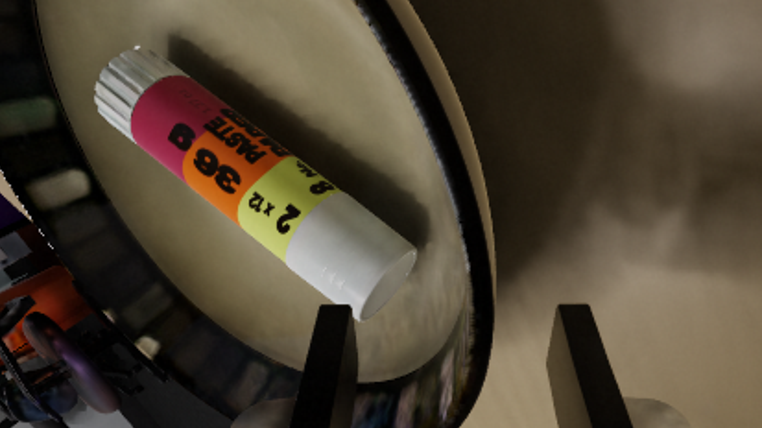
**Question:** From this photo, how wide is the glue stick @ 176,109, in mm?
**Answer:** 28 mm, roughly.

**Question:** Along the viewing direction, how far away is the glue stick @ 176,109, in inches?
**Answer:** Depth: 6.6 in.

